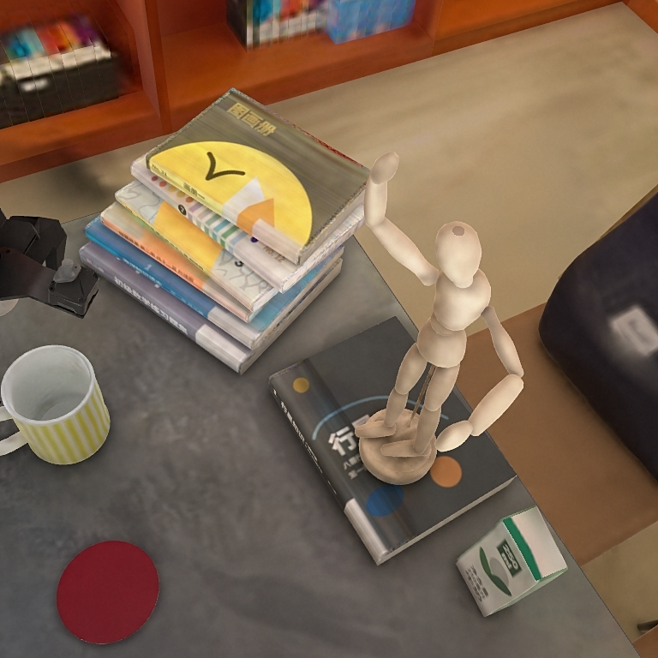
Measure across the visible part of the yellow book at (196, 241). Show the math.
True size ≈ 3.4 cm
Opposite edges: (185, 256), (204, 232)
Size in the image = sqrt((204 - 185)^2 + (256 - 232)^2) = 31 px
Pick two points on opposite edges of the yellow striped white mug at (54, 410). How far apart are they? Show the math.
True size ≈ 11.5 cm
Opposite edges: (54, 345), (54, 463)
Size in the image = 463 - 345 = 118 px
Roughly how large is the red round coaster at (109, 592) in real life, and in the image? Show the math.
True size ≈ 8.7 cm
Opposite edges: (73, 558), (141, 626)
Size in the image = sqrt((141 - 73)^2 + (626 - 558)^2) = 96 px
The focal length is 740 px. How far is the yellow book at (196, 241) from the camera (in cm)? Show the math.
Depth = focal length * true size / size in the image = 740 * 3.4 / 31 = 81.2 cm
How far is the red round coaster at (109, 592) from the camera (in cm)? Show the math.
Depth = focal length * true size / size in the image = 740 * 8.7 / 96 = 67.1 cm
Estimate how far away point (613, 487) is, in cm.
112.0
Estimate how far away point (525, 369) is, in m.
1.215
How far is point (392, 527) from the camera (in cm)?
68.2
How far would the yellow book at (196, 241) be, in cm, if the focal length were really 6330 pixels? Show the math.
Depth = focal length * true size / size in the image = 6330 * 3.4 / 31 = 694.3 cm
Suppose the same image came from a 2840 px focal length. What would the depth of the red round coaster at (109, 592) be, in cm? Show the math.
Depth = focal length * true size / size in the image = 2840 * 8.7 / 96 = 257.4 cm
